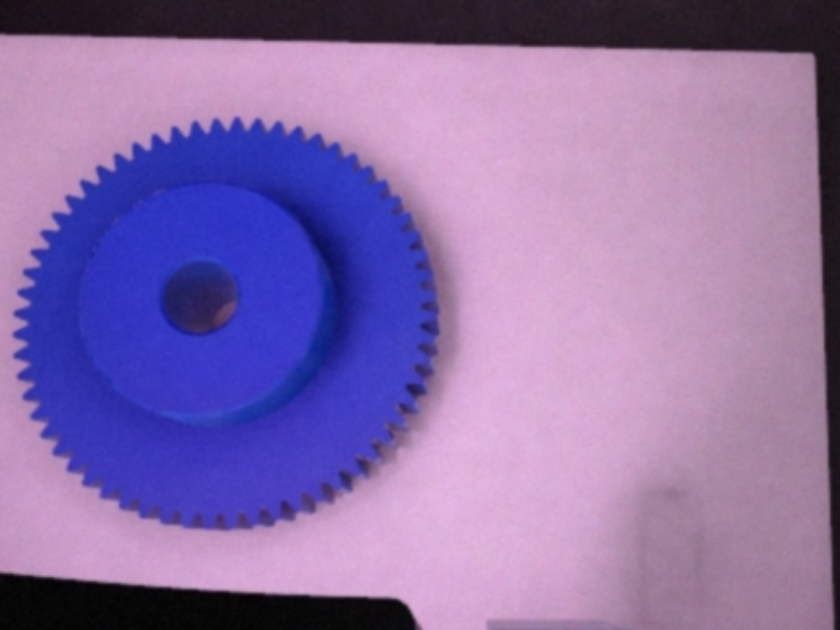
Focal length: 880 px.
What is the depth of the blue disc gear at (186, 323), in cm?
13.1
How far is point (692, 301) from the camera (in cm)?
13.9
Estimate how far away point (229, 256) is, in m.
0.120
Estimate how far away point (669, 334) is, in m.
0.138
